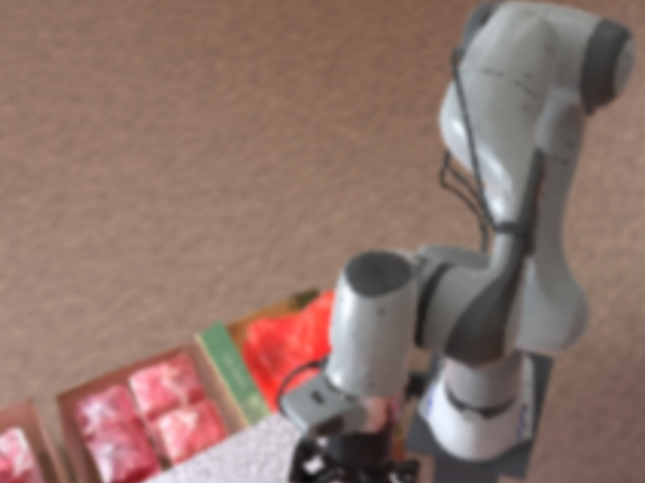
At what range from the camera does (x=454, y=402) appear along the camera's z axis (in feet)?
5.146

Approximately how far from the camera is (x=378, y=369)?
1069 mm

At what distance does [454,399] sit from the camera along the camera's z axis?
5.128 ft

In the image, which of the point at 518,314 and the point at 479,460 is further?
the point at 479,460

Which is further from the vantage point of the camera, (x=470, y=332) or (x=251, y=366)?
(x=251, y=366)

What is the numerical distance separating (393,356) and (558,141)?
45.1 cm

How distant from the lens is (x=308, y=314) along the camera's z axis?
2.218 metres

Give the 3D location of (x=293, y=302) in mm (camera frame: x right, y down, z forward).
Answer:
(-62, 133, 2316)

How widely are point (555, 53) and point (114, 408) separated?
1306 millimetres

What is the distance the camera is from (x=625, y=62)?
1.274 metres

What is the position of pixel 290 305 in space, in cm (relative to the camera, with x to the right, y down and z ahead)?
(-6.9, 14.0, 231.9)

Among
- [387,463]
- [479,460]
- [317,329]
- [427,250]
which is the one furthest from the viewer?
[317,329]

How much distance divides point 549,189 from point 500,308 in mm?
333

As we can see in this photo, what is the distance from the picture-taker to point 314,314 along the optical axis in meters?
2.217

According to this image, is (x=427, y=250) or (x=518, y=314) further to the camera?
(x=427, y=250)

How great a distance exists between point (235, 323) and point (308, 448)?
1109mm

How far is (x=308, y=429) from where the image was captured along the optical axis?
1.075 metres

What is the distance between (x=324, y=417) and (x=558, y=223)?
0.480 m

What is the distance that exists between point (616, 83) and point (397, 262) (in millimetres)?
408

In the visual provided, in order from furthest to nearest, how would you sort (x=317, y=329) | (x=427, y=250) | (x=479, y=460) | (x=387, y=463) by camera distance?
(x=317, y=329), (x=479, y=460), (x=427, y=250), (x=387, y=463)

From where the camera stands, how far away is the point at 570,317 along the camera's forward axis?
135.4cm

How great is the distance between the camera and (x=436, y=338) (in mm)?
1110

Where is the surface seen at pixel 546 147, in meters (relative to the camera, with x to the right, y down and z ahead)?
(0.286, -0.120, 1.366)
